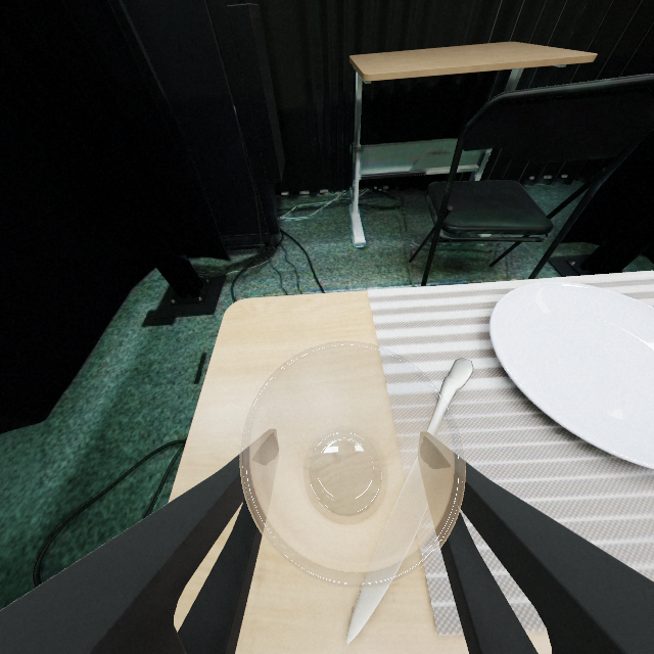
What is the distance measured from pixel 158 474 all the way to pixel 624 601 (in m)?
1.140

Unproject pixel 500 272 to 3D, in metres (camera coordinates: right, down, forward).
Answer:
(0.988, -0.312, 1.374)

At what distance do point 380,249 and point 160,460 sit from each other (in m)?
1.533

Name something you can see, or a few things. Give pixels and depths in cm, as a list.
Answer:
- folding chair (551, 121): 68.0 cm
- silver table knife (364, 611): 15.4 cm

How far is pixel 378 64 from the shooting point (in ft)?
3.422

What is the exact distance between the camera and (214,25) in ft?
2.904

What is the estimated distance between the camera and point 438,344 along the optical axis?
0.888 feet

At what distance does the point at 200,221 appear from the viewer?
1.395 meters

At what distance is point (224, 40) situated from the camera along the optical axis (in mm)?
914

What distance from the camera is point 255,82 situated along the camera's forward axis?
1014 mm

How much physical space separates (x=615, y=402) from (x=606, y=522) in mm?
106

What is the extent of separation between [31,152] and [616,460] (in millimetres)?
1824

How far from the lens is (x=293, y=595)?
0.531 ft

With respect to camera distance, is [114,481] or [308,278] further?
[308,278]

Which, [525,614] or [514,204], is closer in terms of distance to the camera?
[525,614]

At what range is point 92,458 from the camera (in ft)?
2.933

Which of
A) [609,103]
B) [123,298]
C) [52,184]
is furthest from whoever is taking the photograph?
[123,298]

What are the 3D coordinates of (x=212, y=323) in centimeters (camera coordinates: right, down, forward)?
(-60.2, -1.9, 126.2)
